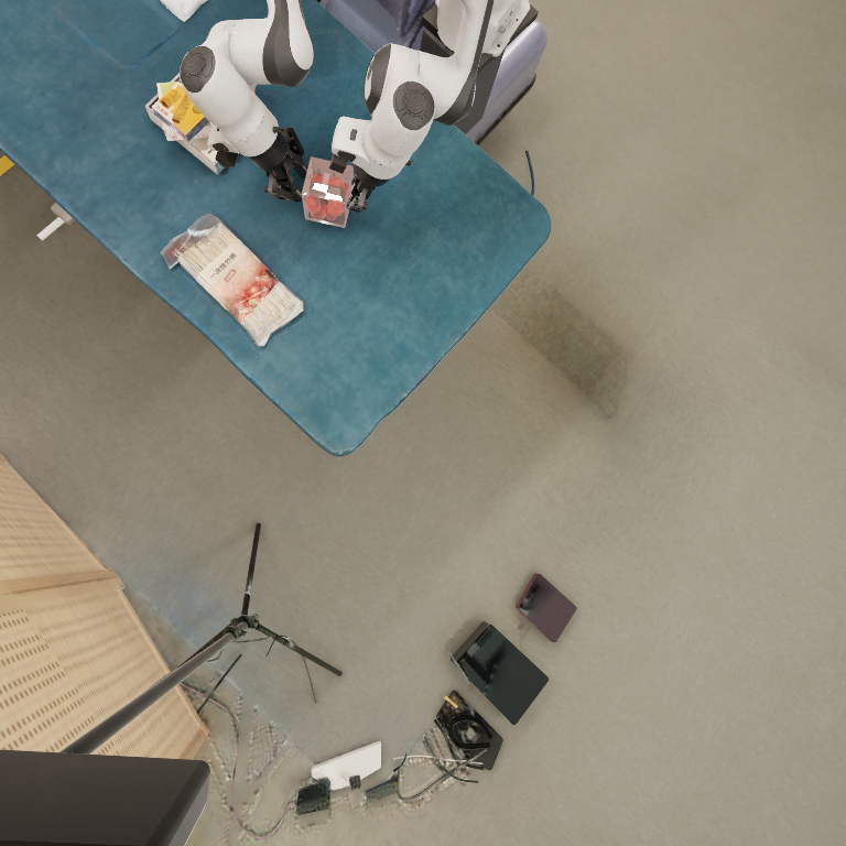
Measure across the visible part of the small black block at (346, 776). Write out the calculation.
Physical size ≈ 23.8 cm
Endpoints: (297, 796), (380, 764)
Size in pixels = √((380 - 297)² + (796 - 764)²) = 89 px
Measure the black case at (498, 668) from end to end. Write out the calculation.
Physical size ≈ 24.4 cm
Endpoints: (468, 638), (531, 702)
Size in pixels = √((531 - 468)² + (702 - 638)²) = 90 px
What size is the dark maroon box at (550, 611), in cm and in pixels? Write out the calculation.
Physical size ≈ 15.7 cm
Endpoints: (525, 589), (566, 626)
Size in pixels = √((566 - 525)² + (626 - 589)²) = 55 px
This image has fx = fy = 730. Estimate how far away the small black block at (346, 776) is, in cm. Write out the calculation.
Distance from the camera = focal length · physical size / size in pixels = 730 · 23.8 / 89 = 195.2 cm
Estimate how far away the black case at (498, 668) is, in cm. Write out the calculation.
Distance from the camera = focal length · physical size / size in pixels = 730 · 24.4 / 90 = 197.9 cm
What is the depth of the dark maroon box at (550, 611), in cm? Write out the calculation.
Distance from the camera = focal length · physical size / size in pixels = 730 · 15.7 / 55 = 208.4 cm
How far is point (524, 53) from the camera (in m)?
2.048
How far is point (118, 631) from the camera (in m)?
1.824
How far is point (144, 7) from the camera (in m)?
1.565
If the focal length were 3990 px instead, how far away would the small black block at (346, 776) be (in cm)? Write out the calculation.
Distance from the camera = focal length · physical size / size in pixels = 3990 · 23.8 / 89 = 1067.0 cm
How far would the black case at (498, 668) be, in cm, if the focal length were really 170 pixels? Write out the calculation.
Distance from the camera = focal length · physical size / size in pixels = 170 · 24.4 / 90 = 46.1 cm
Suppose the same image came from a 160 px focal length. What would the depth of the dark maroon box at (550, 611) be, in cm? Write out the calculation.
Distance from the camera = focal length · physical size / size in pixels = 160 · 15.7 / 55 = 45.7 cm
